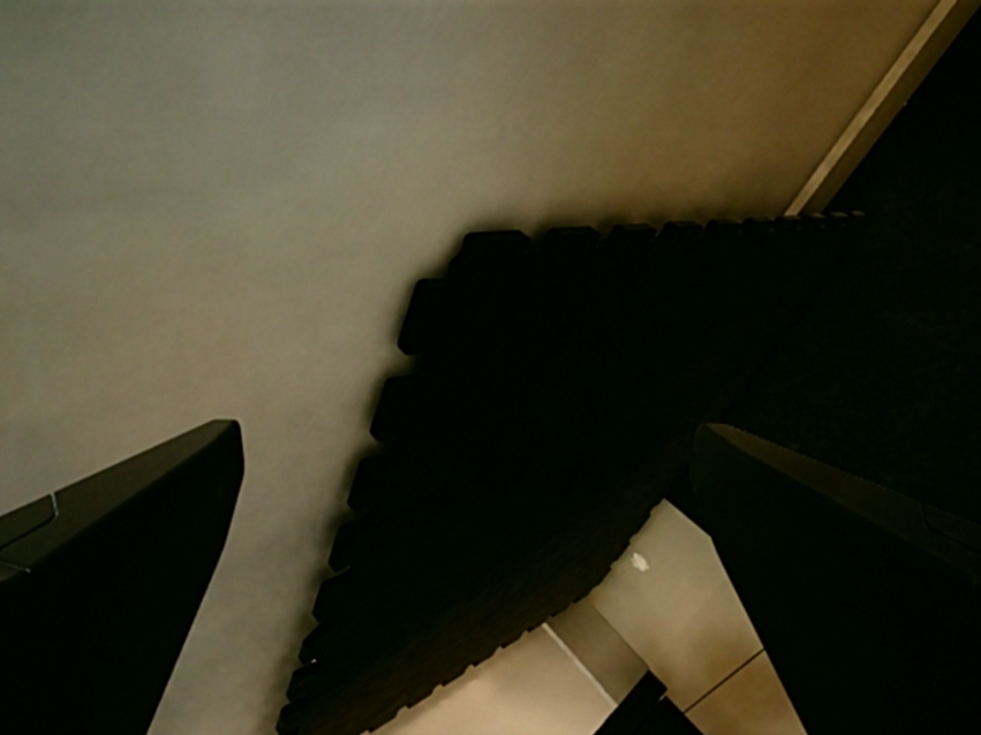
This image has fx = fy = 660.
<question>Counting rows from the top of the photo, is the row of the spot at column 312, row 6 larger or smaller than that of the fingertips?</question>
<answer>Smaller</answer>
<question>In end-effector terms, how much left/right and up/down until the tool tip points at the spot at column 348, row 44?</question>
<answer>Left: 1.2in / up: 2.7in</answer>
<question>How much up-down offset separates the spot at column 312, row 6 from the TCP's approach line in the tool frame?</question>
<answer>Up: 3.1in</answer>
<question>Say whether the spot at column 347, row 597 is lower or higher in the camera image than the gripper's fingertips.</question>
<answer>Lower</answer>
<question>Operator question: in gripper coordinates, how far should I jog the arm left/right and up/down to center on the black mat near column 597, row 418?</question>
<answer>Right: 5.1in / down: 7.4in</answer>
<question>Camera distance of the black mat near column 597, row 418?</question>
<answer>21.2in</answer>
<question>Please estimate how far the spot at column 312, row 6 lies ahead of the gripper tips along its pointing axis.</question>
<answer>3.9in</answer>
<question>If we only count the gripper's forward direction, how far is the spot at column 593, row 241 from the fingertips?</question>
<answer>10.0in</answer>
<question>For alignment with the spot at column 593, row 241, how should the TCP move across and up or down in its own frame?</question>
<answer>Right: 3.1in / down: 0.6in</answer>
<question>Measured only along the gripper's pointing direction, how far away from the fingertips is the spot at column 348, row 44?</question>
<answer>4.4in</answer>
